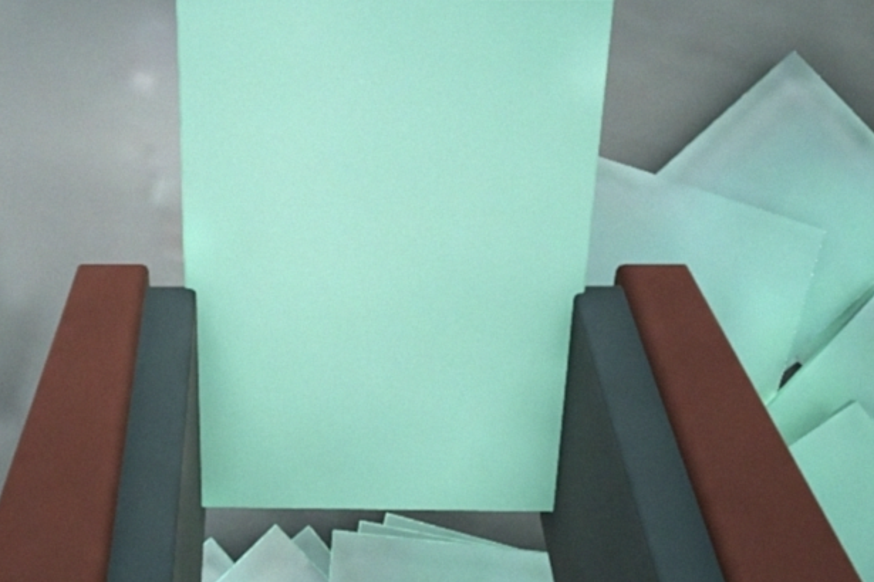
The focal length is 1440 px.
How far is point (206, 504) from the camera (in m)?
0.093
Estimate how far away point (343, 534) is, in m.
0.151
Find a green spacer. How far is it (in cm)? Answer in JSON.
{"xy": [382, 359], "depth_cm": 8.8}
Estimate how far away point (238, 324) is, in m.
0.087
